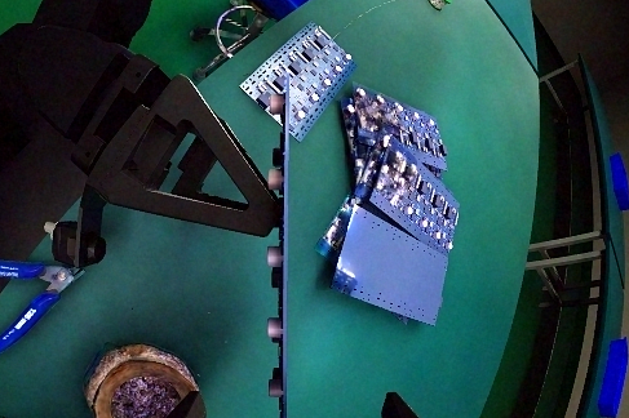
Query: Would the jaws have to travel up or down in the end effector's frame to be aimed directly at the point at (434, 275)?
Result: To aim directly at the point at (434, 275), the end effector must shift, in its own frame, down.
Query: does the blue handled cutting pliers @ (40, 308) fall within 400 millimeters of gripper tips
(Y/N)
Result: Y
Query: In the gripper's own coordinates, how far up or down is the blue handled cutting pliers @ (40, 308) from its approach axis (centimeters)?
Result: The up/down move of the end effector in its own frame that lines it up with the blue handled cutting pliers @ (40, 308) is 7.8 centimeters down.
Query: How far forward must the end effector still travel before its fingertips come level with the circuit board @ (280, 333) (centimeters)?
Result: The circuit board @ (280, 333) is 5.4 centimeters ahead.
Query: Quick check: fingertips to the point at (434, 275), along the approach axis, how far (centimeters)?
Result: 29.6 centimeters.
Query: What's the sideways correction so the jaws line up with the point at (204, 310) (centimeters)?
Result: Maybe 9.3 centimeters to the left.
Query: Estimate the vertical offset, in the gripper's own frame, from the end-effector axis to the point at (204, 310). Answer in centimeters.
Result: The gripper's vertical error to the point at (204, 310), expressed in its own frame, is 12.1 centimeters down.
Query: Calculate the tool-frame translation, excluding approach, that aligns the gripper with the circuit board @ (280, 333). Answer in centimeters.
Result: Go 0.7 centimeters to the left and 1.6 centimeters down.
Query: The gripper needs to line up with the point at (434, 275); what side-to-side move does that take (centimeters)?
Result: Something like 19.1 centimeters to the right.
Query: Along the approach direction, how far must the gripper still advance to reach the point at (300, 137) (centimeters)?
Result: Still 34.8 centimeters.
